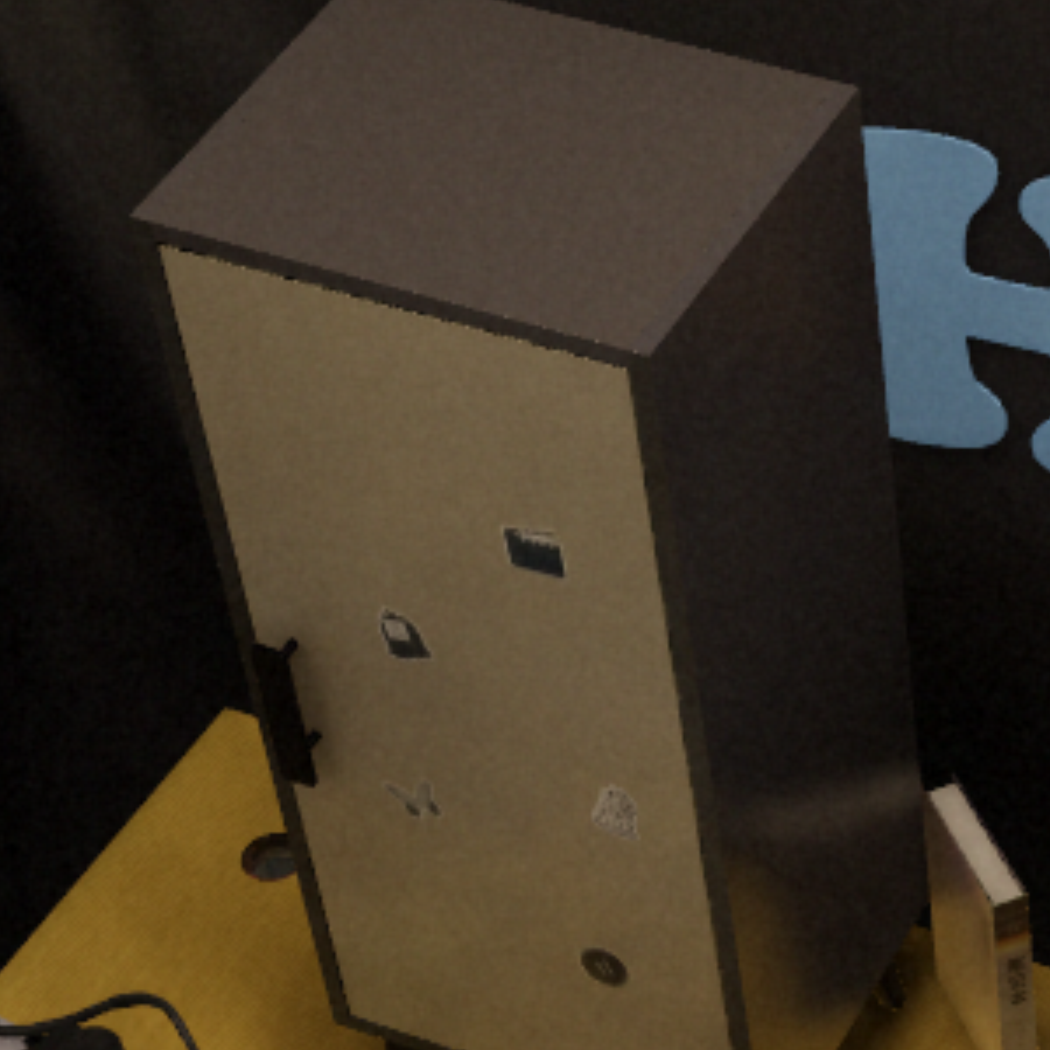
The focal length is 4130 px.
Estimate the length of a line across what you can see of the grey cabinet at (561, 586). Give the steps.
Physical span ≈ 50.3 cm
Edge pixels: (231, 615), (899, 557)
Span in the image = √((899 − 231)² + (615 − 557)²) = 671 px
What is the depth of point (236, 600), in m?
3.055
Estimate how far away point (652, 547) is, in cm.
281.4
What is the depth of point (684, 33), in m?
3.386
